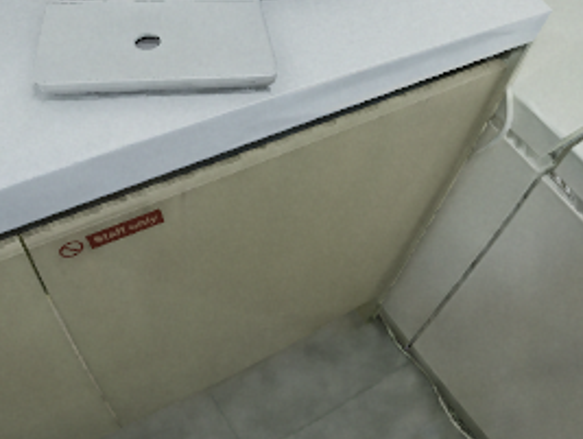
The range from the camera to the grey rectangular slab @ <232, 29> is four hundred thirteen millimetres.
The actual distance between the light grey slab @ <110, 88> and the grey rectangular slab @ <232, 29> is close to one hundred six millimetres.
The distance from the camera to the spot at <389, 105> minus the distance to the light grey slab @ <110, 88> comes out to one hundred ninety-six millimetres.
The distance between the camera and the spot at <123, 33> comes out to three hundred ninety-three millimetres.
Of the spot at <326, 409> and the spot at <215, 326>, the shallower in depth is the spot at <215, 326>.
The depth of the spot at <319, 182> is five hundred ninety-eight millimetres.
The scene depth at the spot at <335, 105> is four hundred seventy-four millimetres.
